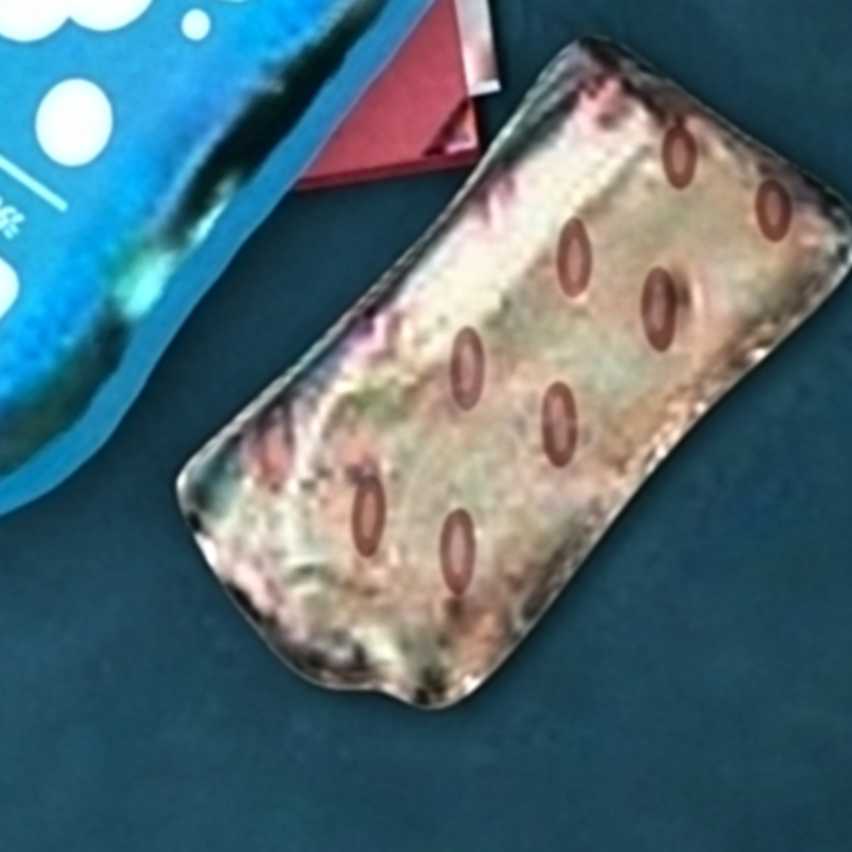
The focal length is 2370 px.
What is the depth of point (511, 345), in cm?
56.1
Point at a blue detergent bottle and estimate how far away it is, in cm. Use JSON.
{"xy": [4, 253], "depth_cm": 52.5}
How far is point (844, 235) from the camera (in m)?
0.560
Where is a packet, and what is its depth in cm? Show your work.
Pixel: (336, 498)
Opposite edges: (269, 645), (737, 129)
Size in the image = √((737 - 269)² + (645 - 129)²) = 697 px
Physical size ≈ 16.6 cm
Depth = focal length × physical size / size in the image = 2370 × 16.6 / 697 = 56.4 cm
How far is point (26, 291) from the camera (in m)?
0.523
